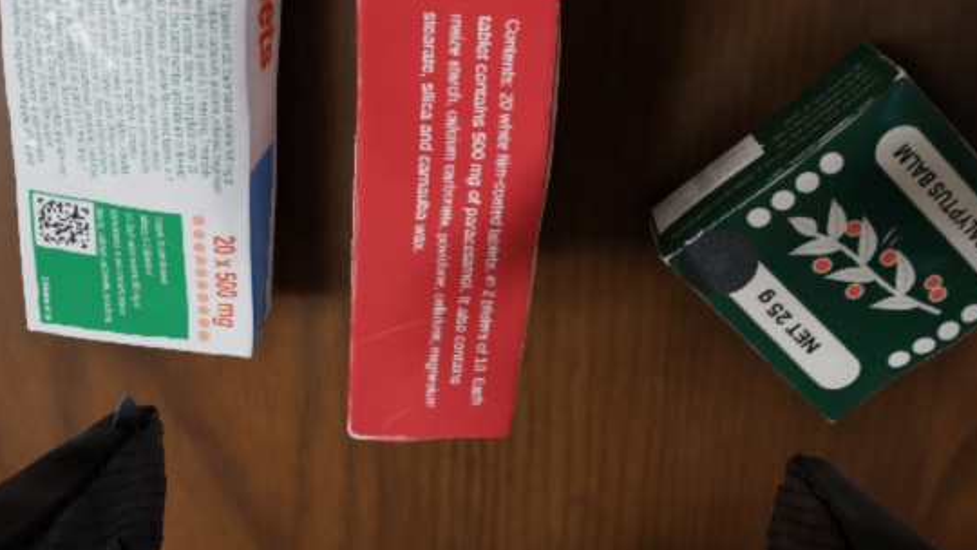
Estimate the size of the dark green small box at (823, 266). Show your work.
Actual span: about 6.2 cm
Endpoints: (738, 334), (973, 148)
Span in pixels = sqrt((973 - 738)^2 + (334 - 148)^2) = 300 px
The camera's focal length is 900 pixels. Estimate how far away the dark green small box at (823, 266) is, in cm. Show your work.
Depth = focal length * actual span / span in pixels = 900 * 6.2 / 300 = 18.6 cm
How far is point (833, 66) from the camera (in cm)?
20.1
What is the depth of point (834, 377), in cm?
20.4
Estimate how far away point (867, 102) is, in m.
0.178
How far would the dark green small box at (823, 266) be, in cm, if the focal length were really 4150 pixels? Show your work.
Depth = focal length * actual span / span in pixels = 4150 * 6.2 / 300 = 85.8 cm
